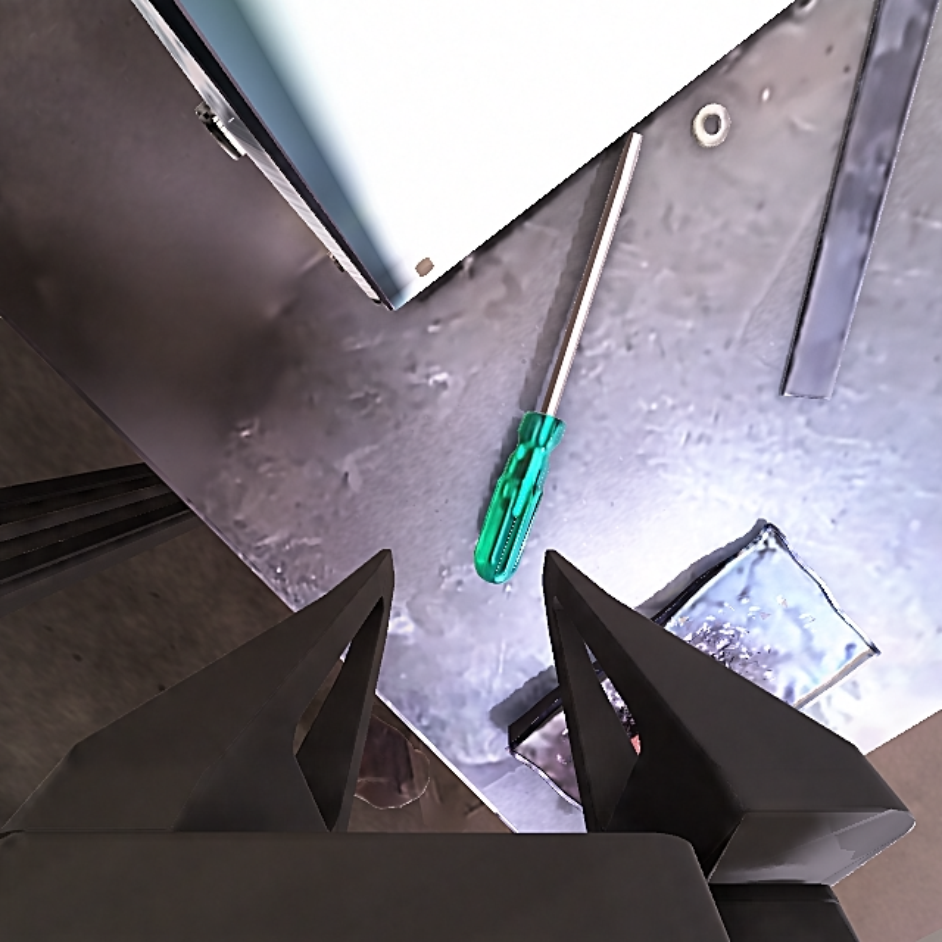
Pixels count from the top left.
Need depth of point (716, 592) from the camera.
Options: 2.1 inches | 8.1 inches | 4.2 inches | 1.1 inches
8.1 inches
Give me the side offset to the small off-white ring at (707, 143), measured from the fingertips.
Options: right: 4.5 inches | left: 4.5 inches
right: 4.5 inches
How far apart are the jaw tips and the green screwdriver at (496, 536)?
Options: 1.3 inches | 2.5 inches | 5.0 inches | 0.7 inches
2.5 inches
